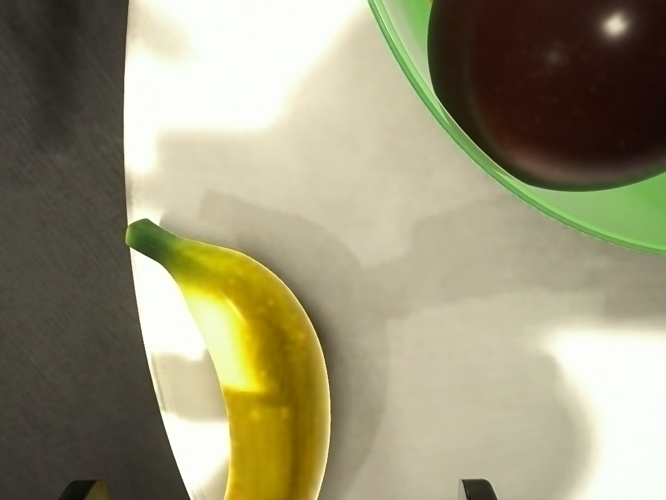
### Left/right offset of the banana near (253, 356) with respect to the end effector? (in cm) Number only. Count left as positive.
1.2

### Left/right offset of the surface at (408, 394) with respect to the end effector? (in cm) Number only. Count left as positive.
-4.4

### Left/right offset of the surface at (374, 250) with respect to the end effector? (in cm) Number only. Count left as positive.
-2.8

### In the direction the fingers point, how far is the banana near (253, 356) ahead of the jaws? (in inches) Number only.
1.1

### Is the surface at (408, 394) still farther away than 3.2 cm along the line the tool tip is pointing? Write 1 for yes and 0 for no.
1

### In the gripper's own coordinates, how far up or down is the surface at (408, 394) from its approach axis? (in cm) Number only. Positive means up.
-2.1

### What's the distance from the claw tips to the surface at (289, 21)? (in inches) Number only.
5.3

